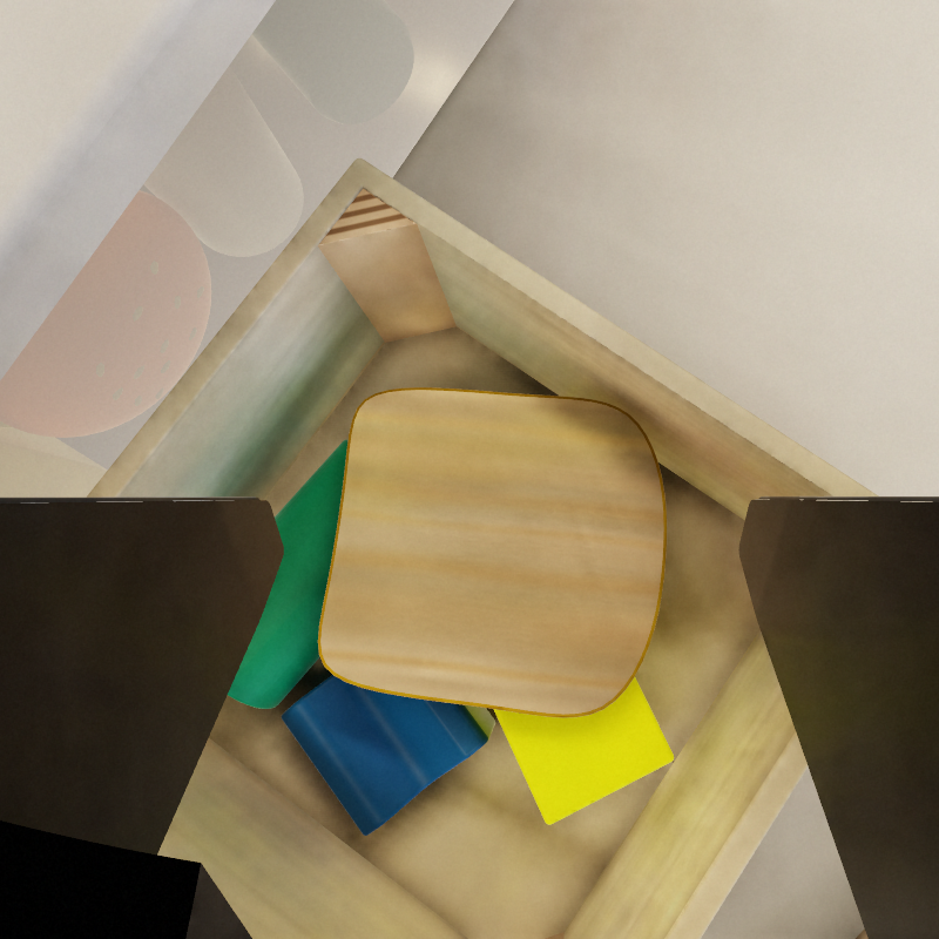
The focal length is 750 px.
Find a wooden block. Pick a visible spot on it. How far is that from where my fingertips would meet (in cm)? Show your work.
Where the fingertips would meet: pixel (510, 522), depth: about 11.9 cm
Wooden block: pixel (538, 512), depth: about 15.4 cm
Ahead = object depth - fingertip depth = 15.4 - 11.9 = 3.5 cm
Right of the fingertips: about 0.4 cm
Down from the fingertips: about 0.0 cm
Total distance = sqrt(ahead^2 + right^2 + down^2) = sqrt(3.5^2 + 0.4^2 + 0.0^2) = 3.5 cm
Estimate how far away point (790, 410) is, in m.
0.200
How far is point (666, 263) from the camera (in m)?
0.207
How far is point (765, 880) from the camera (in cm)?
18.2
